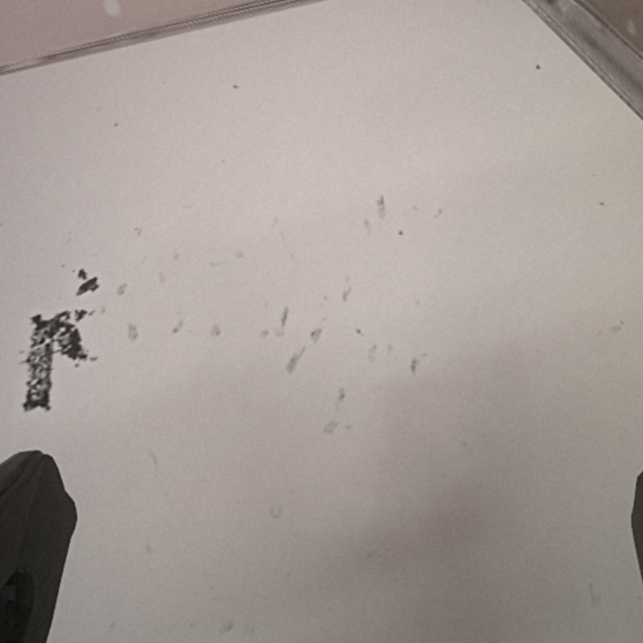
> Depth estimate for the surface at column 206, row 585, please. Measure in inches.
The z-distance from the camera to the surface at column 206, row 585 is 8 inches.
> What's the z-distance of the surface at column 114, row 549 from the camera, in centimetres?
The depth of the surface at column 114, row 549 is 23 centimetres.
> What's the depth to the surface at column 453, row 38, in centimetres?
The estimated depth of the surface at column 453, row 38 from the camera is 38 centimetres.
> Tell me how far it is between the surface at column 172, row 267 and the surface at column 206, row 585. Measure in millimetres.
Measured point to point, the surface at column 172, row 267 and the surface at column 206, row 585 are 134 millimetres apart.
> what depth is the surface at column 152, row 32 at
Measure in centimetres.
From the viewpoint of this photo, the surface at column 152, row 32 is 45 centimetres away.
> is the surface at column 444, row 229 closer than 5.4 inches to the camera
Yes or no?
No.
